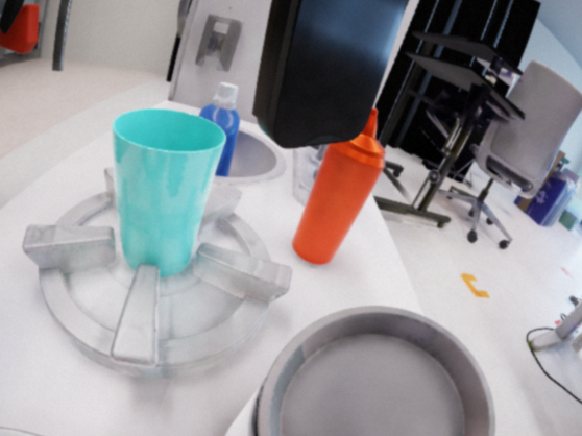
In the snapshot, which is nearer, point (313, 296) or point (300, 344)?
point (300, 344)

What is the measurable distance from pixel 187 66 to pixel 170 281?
0.35m

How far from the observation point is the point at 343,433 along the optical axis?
5.9 centimetres

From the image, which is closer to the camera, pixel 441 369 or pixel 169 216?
pixel 441 369

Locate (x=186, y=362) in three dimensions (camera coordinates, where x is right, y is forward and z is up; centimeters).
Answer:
(-4.2, 10.1, -5.7)

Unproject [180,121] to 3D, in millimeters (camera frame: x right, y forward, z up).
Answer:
(-53, 128, 46)

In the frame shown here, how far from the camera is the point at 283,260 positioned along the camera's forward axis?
190 mm

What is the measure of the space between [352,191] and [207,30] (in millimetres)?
319

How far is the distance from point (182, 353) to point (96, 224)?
95mm

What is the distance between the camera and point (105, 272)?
0.400 ft

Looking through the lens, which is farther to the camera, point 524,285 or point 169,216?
point 524,285

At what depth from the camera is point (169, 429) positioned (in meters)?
0.09

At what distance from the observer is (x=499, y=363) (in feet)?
2.40

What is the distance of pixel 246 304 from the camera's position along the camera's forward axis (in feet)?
0.45

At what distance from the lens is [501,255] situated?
4.856ft

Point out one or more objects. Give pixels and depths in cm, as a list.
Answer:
- office chair (516, 163): 123.9 cm
- red sauce bottle (325, 223): 17.5 cm
- turquoise cup (168, 159): 9.2 cm

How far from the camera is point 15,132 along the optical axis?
907 mm

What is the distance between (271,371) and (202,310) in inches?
2.97
